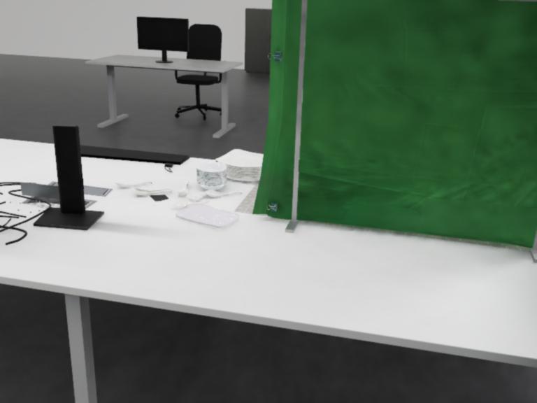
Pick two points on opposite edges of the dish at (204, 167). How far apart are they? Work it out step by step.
Physical size ~ 12.7 cm
Opposite edges: (196, 165), (225, 169)
Apparent size = sqrt((225 - 196)**2 + (169 - 165)**2) = 29 px
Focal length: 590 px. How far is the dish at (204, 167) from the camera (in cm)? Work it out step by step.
Depth = focal length * physical size / apparent size = 590 * 12.7 / 29 = 258.4 cm
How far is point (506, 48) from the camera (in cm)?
184.9
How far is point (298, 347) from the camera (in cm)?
274.4
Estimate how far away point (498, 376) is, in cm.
257.9
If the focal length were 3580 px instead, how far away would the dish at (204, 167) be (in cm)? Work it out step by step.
Depth = focal length * physical size / apparent size = 3580 * 12.7 / 29 = 1567.8 cm
